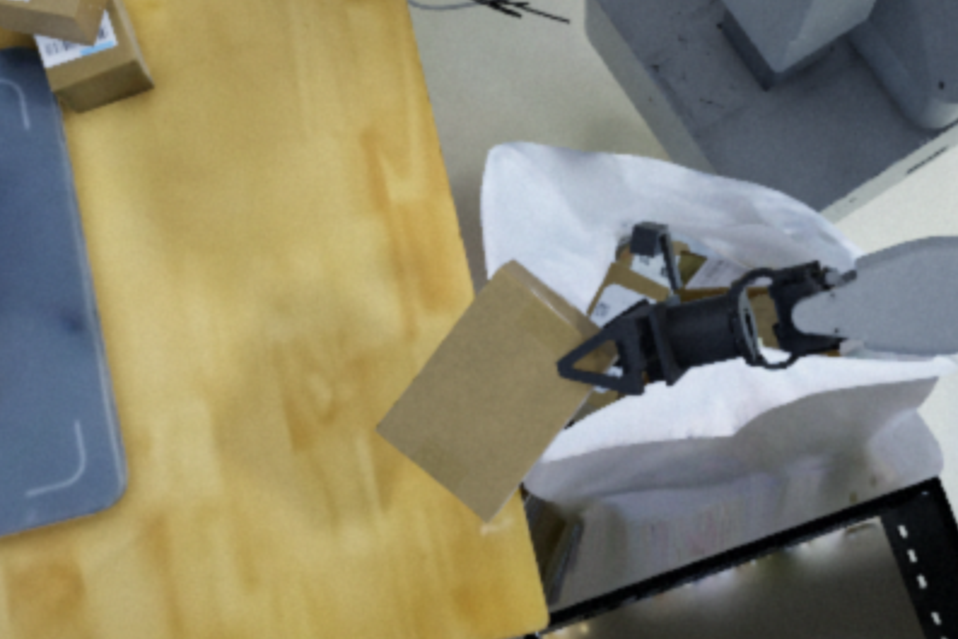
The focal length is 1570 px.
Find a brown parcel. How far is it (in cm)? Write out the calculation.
Location: (474, 435)
Opposite edges: (432, 475), (567, 301)
Apparent span = sqrt((567 - 432)^2 + (475 - 301)^2) = 220 px
Actual span ≈ 19.5 cm
Depth = focal length * actual span / apparent span = 1570 * 19.5 / 220 = 139.2 cm
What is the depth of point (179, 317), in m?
1.624
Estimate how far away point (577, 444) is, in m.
1.491
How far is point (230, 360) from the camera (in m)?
1.616
